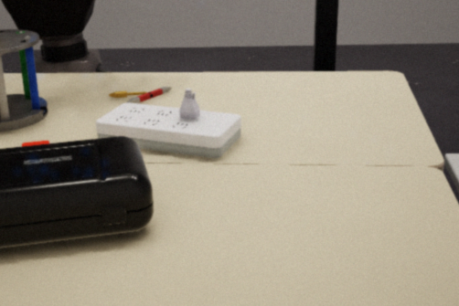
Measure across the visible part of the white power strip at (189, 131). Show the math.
Real size ≈ 19.1 cm
Opposite edges: (96, 122), (240, 137)
Apparent size = √((240 - 96)² + (137 - 122)²) = 145 px
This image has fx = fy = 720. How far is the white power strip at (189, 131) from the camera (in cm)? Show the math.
Depth = focal length × real size / apparent size = 720 × 19.1 / 145 = 94.8 cm
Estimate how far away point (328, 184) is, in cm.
81.5
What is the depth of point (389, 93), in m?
1.10
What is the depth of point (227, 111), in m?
1.06
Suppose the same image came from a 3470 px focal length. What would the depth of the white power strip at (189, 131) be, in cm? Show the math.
Depth = focal length × real size / apparent size = 3470 × 19.1 / 145 = 457.1 cm
